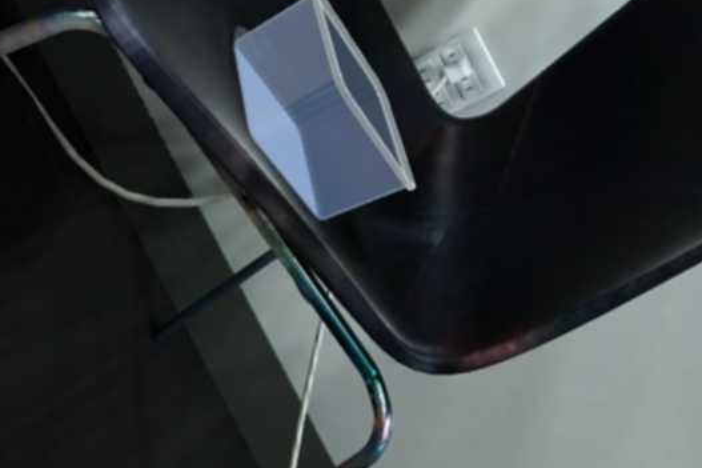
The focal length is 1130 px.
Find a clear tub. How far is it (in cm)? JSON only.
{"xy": [324, 98], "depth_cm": 78.4}
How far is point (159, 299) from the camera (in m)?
1.403
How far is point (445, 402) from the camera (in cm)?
136.1
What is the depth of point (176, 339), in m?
1.396
